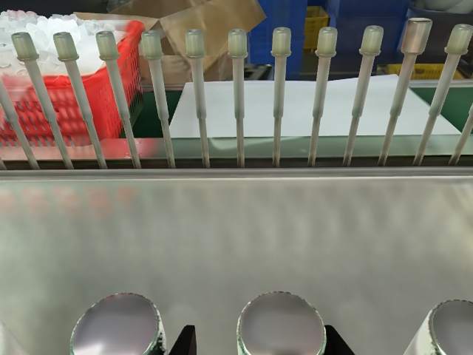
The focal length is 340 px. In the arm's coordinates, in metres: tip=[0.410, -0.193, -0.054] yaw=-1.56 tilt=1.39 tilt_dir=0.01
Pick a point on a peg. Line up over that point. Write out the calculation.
Peg: pixel (63, 50)
Where the gripper would land: (257, 353)
Gap right in the picture: about -0.207 m
Gap up in the picture: about 0.342 m
Picture right, in the arm's axes = (cos(yaw), sin(yaw)) = (cos(-1.56), sin(-1.56)) = (0.011, -1.000)
Picture up, in the arm's axes = (-sin(yaw), cos(yaw)) = (1.000, 0.011)
Move = gap right * picture right + gap up * picture up = -0.207 * (0.011, -1.000) + 0.342 * (1.000, 0.011) = (0.340, 0.211) m
Target = tip + move = (0.410, -0.193) + (0.340, 0.211) = (0.750, 0.018) m
Length of the move = sqrt(0.340^2 + 0.211^2) = 0.400 m
Lined up to begin with (within 0.02 m)? 0.400 >= 0.02, so no
